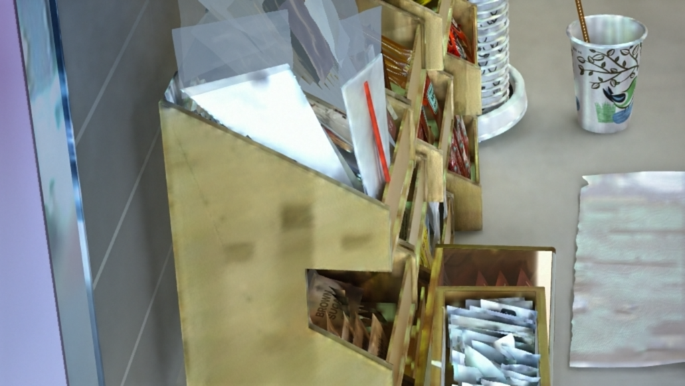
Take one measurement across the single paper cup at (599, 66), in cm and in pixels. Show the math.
Actual size ≈ 13.3 cm
Edges: (587, 129), (610, 14)
Apparent size = √((610 - 587)² + (129 - 14)²) = 117 px
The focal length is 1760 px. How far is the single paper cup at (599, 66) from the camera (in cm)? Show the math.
Depth = focal length · actual size / apparent size = 1760 · 13.3 / 117 = 200.1 cm
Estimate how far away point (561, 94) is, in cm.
207.8
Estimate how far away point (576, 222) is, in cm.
180.9
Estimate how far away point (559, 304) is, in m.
1.67
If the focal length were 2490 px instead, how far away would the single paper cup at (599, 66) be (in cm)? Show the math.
Depth = focal length · actual size / apparent size = 2490 · 13.3 / 117 = 283.1 cm
